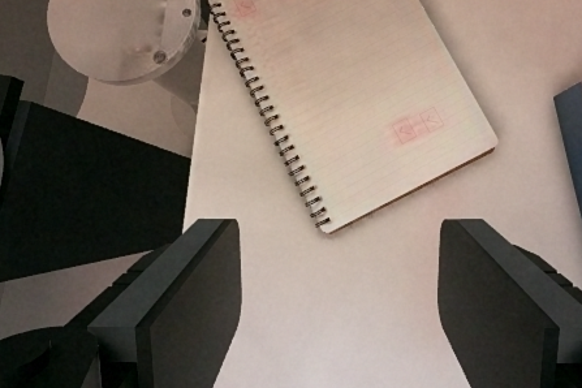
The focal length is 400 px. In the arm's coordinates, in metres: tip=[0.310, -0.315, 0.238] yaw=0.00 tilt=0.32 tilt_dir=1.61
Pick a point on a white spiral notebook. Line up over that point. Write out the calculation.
White spiral notebook: pixel (324, 91)
Where the gripper would land: (338, 228)
Error right in the image ≈ -0.010 m
Error up in the image ≈ 0.100 m
Image right, in the arm's axes = (cos(yaw), sin(yaw)) = (cos(0.00), sin(0.00)) = (1.000, 0.000)
Image up, in the arm's axes = (-sin(yaw), cos(yaw)) = (0.000, 1.000)
Move = error right × image right + error up × image up = -0.010 × (1.000, 0.000) + 0.100 × (0.000, 1.000) = (-0.010, 0.100) m
Goal = tip + move = (0.310, -0.315) + (-0.010, 0.100) = (0.300, -0.215) m
Distance to move = √((-0.010)² + 0.100²) = 0.100 m
Lined up to begin with (within 0.02 m)? 0.100 ≥ 0.02, so no
